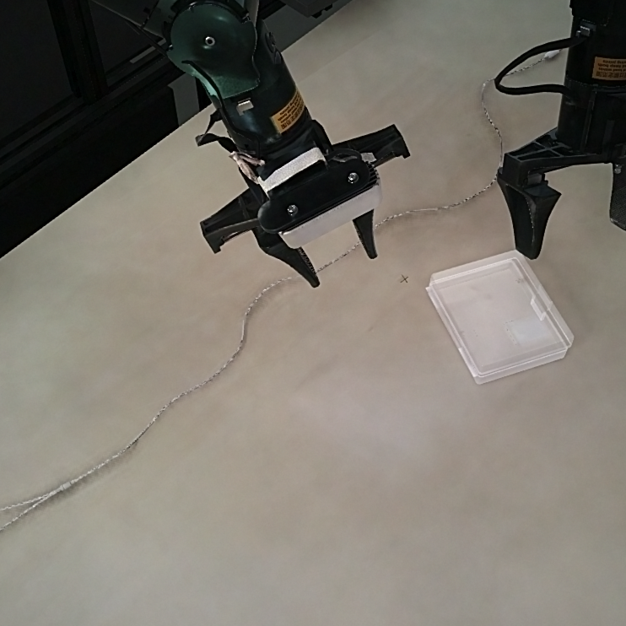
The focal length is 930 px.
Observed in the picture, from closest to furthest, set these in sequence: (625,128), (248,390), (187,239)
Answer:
(625,128), (248,390), (187,239)

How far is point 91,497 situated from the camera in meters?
0.744

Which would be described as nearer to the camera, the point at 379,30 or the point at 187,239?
the point at 187,239

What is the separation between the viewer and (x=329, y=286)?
0.869 metres

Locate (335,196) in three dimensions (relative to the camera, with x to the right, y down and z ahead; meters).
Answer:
(0.015, -0.076, 0.604)

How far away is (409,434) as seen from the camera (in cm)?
77.7

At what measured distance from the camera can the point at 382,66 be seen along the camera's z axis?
105.4 centimetres

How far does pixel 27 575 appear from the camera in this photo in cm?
70.7

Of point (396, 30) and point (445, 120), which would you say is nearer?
point (445, 120)

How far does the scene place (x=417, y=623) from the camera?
684mm

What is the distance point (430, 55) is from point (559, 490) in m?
0.545

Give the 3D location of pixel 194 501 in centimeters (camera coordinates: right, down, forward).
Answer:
(-9.5, 15.1, 74.2)

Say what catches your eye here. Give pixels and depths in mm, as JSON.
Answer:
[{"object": "thin braided cable", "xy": [67, 483], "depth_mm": 739}, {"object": "clear case", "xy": [523, 316], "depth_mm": 811}]

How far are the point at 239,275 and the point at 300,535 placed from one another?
10.45 inches

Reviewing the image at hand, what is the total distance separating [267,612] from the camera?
2.263 ft

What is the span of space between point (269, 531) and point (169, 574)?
0.272 ft

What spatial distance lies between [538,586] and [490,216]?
0.373 metres

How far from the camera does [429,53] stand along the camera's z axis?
3.501 ft
